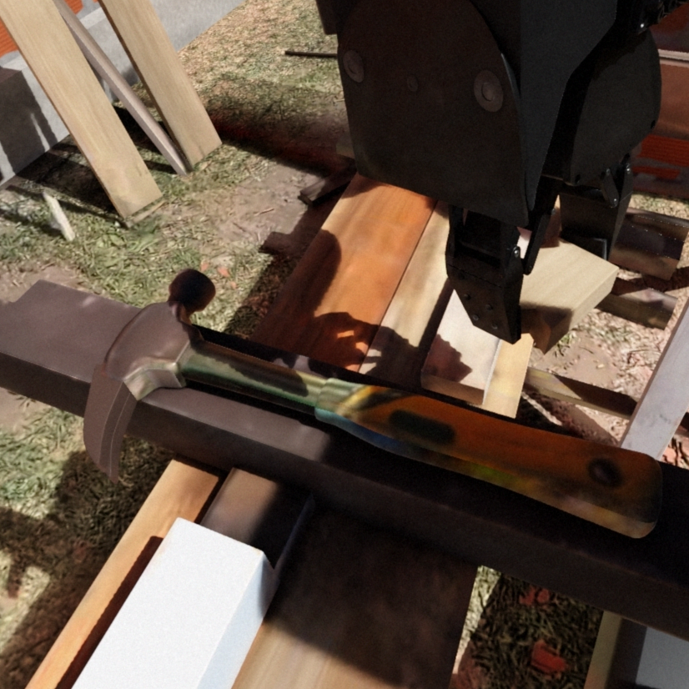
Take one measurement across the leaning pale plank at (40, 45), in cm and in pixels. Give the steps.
True size ≈ 13.8 cm
Edge pixels: (22, 56), (69, 30)
Apparent size = √((69 - 22)² + (56 - 30)²) = 54 px
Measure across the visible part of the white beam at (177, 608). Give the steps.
True size ≈ 7.2 cm
Edge pixels: (136, 583), (247, 651)
Apparent size = √((247 - 136)² + (651 - 583)²) = 130 px
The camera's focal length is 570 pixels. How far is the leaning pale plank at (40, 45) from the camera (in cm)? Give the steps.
Depth = focal length × true size / apparent size = 570 × 13.8 / 54 = 145.7 cm
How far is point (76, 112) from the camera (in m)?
1.531
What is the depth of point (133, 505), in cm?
109.2
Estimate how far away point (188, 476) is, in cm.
39.3
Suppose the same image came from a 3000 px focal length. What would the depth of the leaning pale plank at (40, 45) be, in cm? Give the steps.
Depth = focal length × true size / apparent size = 3000 × 13.8 / 54 = 766.7 cm
